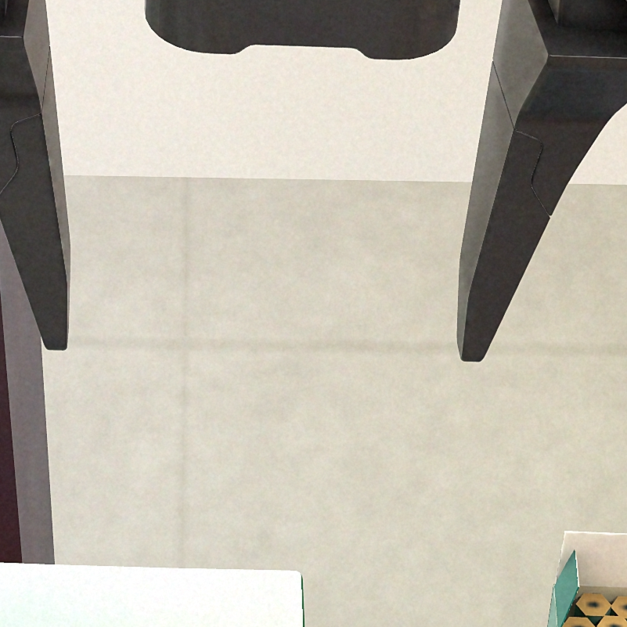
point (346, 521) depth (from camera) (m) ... 2.335
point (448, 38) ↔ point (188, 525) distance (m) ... 1.917
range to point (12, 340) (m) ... 1.026
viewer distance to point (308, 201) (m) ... 2.517
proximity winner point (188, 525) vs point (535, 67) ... point (535, 67)
